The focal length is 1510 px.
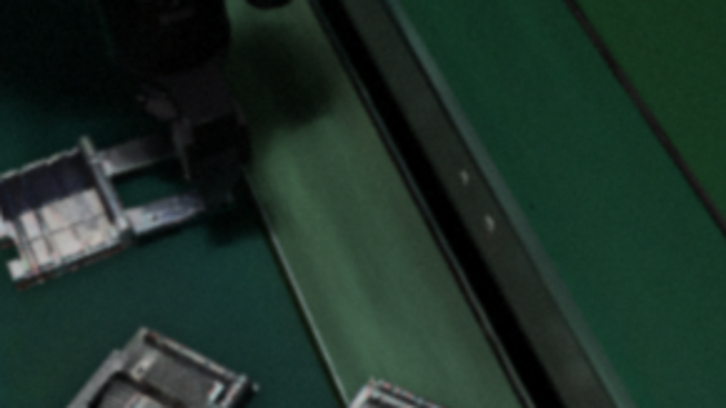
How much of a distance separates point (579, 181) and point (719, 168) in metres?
0.071

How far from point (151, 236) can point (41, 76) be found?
0.156 m

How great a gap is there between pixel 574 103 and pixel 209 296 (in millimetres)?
228

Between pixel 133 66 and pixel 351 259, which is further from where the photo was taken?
pixel 351 259

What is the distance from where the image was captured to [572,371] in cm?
74.0

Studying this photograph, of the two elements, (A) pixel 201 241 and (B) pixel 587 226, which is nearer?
(B) pixel 587 226

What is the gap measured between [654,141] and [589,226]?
0.066 m

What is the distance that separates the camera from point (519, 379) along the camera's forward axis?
0.811 metres

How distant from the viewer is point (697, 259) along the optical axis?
748 mm

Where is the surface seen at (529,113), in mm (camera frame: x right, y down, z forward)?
(88, -47, 811)

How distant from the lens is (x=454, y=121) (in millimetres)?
808

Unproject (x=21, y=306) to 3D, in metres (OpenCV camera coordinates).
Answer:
(-0.196, 0.059, 0.854)

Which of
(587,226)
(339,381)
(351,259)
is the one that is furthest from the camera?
(351,259)

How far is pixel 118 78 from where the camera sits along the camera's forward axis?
96.1 centimetres

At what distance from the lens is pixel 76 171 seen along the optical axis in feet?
2.963

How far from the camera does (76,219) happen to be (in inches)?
34.66

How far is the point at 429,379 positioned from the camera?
814 millimetres

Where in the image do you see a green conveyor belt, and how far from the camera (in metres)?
[639,219], 0.765 metres
